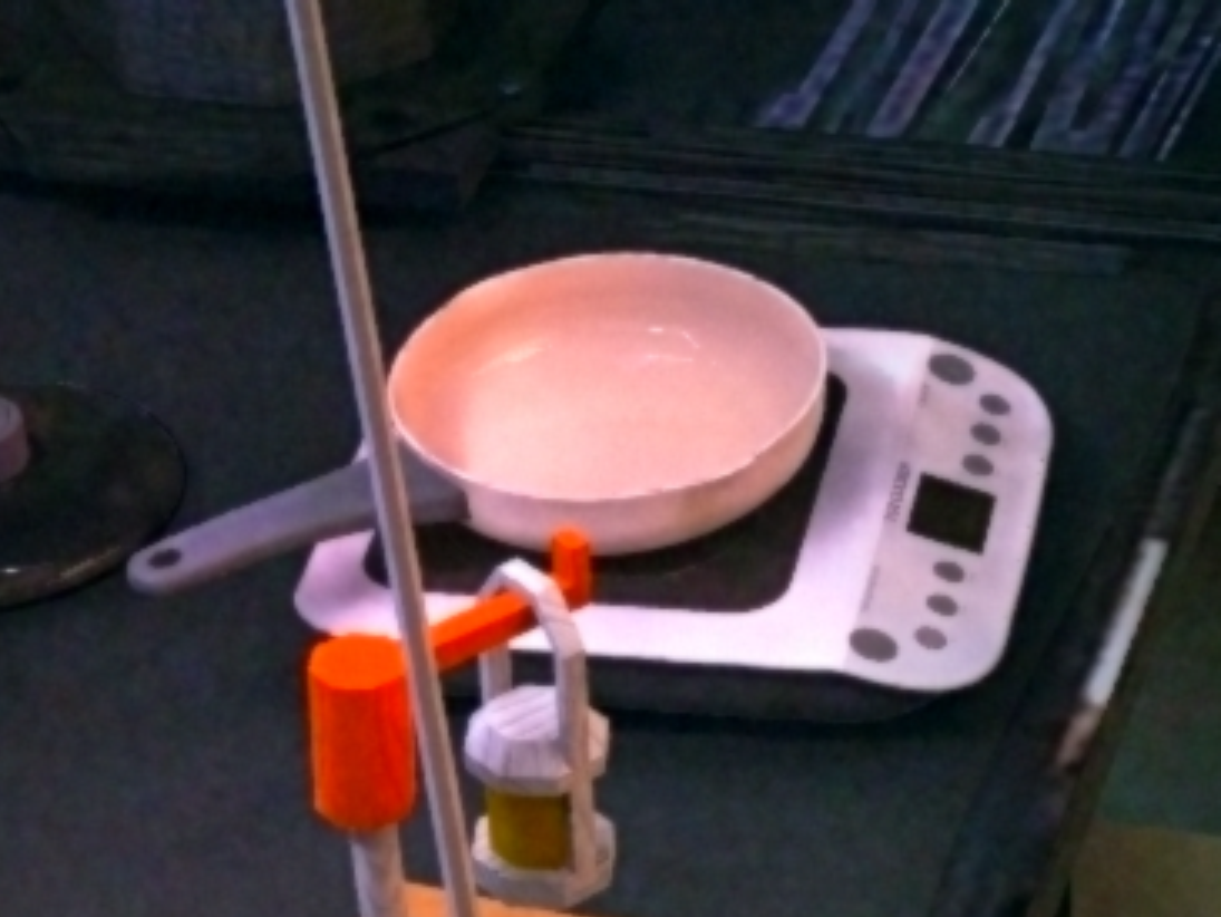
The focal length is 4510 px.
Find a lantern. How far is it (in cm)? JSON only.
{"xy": [526, 848], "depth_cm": 97.6}
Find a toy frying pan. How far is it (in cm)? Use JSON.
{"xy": [653, 406], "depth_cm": 123.2}
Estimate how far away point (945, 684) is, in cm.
113.6
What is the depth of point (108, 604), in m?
1.25
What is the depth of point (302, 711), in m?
1.20
